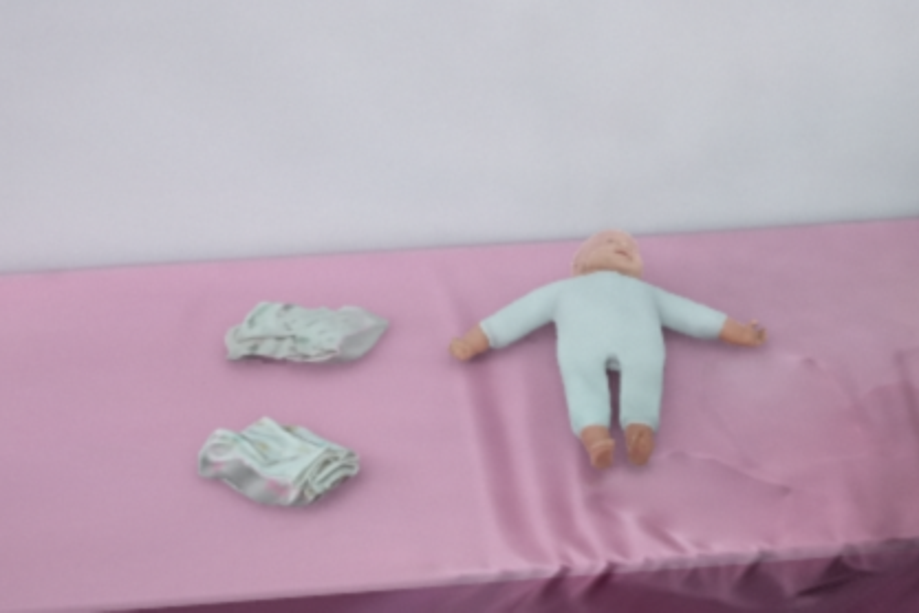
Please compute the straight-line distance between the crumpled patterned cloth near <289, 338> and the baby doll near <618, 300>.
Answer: 49 centimeters.
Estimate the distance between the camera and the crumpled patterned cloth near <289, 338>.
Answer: 225 centimeters.
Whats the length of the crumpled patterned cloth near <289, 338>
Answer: 22 centimeters.
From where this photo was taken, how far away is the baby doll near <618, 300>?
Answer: 225 centimeters.
